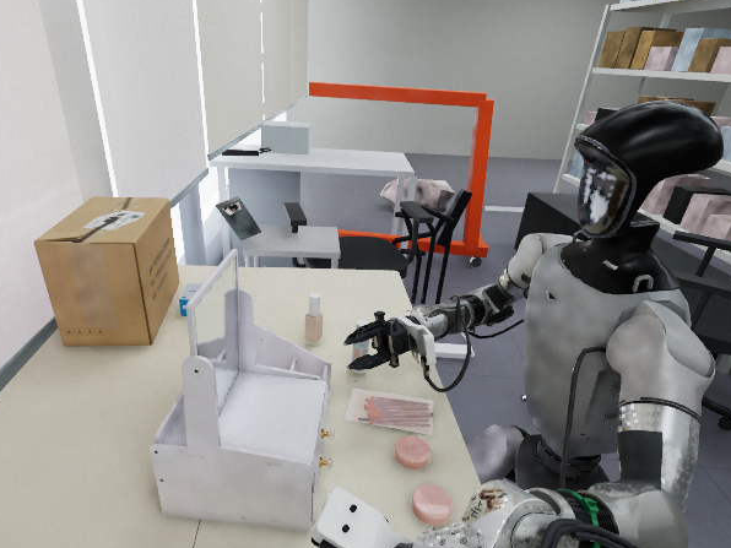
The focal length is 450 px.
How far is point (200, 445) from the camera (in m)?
0.519
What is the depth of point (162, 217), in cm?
99.4
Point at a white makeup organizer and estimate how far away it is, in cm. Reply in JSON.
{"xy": [276, 394], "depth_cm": 62.6}
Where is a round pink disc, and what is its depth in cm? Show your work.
Position in the image: (409, 446)
Endpoints: (393, 448), (430, 457)
Apparent size = sqrt((430 - 393)^2 + (457 - 448)^2) = 38 px
Physical size: about 5.4 cm
Distance = focal length * physical size / apparent size = 450 * 5.4 / 38 = 63.9 cm
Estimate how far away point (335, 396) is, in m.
0.807
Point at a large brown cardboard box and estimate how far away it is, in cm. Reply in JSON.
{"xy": [117, 289], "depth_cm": 84.7}
